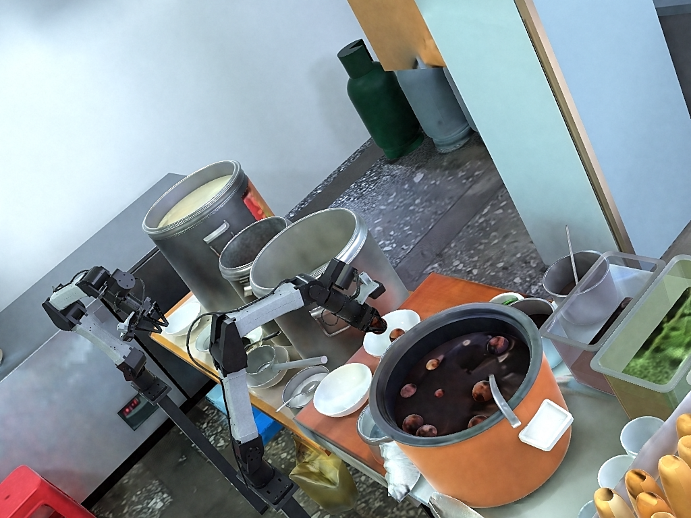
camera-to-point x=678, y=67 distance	309 centimetres
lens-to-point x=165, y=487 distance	339 centimetres
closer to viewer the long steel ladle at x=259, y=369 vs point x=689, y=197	the long steel ladle at x=259, y=369
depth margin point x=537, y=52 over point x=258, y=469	48 centimetres
